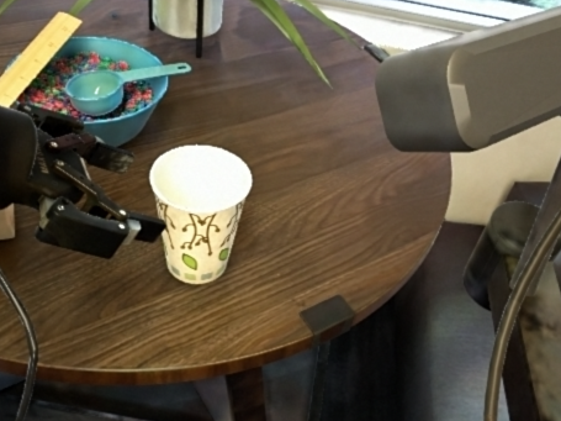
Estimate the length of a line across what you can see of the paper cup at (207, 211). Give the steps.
Real size ≈ 12.8 cm
Opposite edges: (194, 145), (220, 275)
Size in the image = √((220 − 194)² + (275 − 145)²) = 133 px
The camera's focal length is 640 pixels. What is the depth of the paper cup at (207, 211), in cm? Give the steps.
Depth = focal length × real size / size in the image = 640 × 12.8 / 133 = 61.6 cm
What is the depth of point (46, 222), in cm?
44.2
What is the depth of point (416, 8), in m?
1.55
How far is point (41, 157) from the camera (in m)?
0.48
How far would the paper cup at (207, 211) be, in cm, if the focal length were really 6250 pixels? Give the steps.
Depth = focal length × real size / size in the image = 6250 × 12.8 / 133 = 601.5 cm
